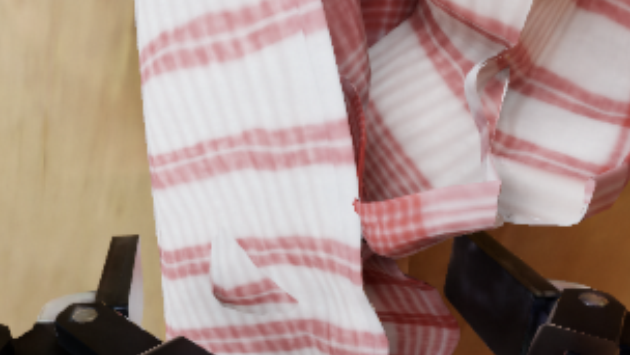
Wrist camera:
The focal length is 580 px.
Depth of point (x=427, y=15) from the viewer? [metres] approx. 0.168 metres
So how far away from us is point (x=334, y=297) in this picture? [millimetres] approx. 156 millimetres
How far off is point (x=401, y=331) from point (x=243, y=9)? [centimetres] approx. 10.9 centimetres
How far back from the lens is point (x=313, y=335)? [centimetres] approx. 16.4 centimetres
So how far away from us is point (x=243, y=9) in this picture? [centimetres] approx. 13.6 centimetres
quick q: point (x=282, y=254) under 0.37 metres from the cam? yep
